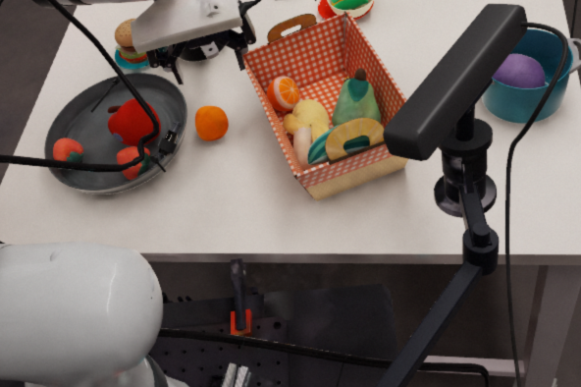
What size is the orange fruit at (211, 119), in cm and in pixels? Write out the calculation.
Physical size ≈ 5.5 cm
Opposite edges: (211, 106), (211, 141)
Size in pixels = 141 - 106 = 35 px
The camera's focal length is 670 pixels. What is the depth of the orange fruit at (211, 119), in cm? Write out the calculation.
Depth = focal length × physical size / size in pixels = 670 × 5.5 / 35 = 105.3 cm
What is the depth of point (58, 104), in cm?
124.1
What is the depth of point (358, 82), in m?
0.960
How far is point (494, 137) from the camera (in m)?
0.941
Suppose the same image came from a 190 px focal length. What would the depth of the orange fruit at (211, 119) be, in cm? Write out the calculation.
Depth = focal length × physical size / size in pixels = 190 × 5.5 / 35 = 29.9 cm
